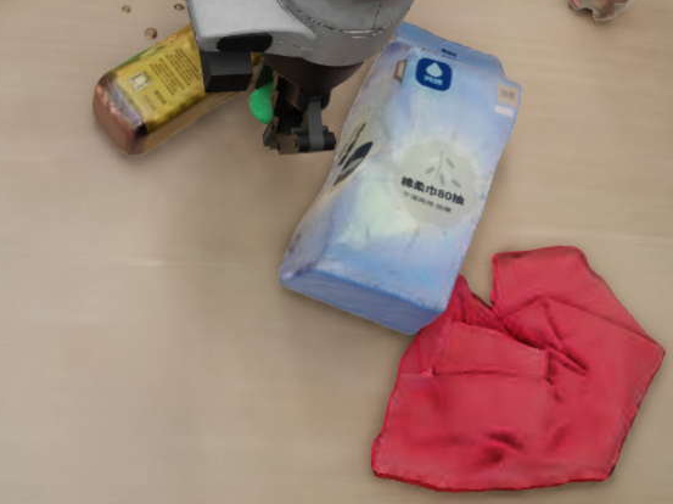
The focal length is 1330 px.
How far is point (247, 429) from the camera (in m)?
0.996
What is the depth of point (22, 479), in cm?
94.4
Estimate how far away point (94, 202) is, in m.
1.030
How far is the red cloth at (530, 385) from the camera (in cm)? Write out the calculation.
Real size ≈ 18.4 cm
Endpoints: (417, 335), (629, 430)
Size in pixels = √((629 - 417)² + (430 - 335)²) = 232 px
Distance = focal length × real size / size in pixels = 1330 × 18.4 / 232 = 105.5 cm
